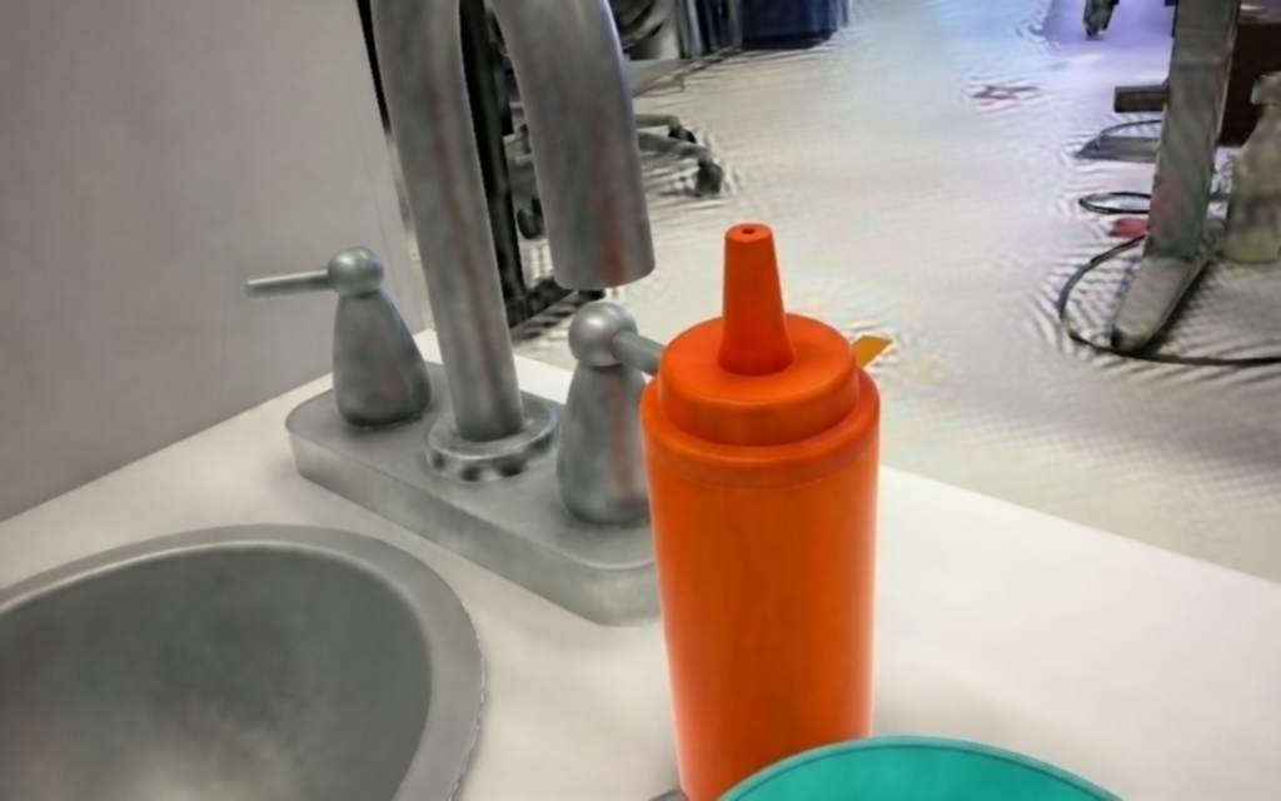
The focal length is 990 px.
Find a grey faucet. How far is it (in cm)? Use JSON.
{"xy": [427, 34], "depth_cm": 22.2}
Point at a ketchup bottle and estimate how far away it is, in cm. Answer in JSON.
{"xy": [805, 610], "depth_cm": 14.4}
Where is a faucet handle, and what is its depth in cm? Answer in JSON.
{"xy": [403, 389], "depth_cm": 30.0}
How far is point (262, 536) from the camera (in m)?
0.277
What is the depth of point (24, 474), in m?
0.308
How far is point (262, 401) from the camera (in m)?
0.364
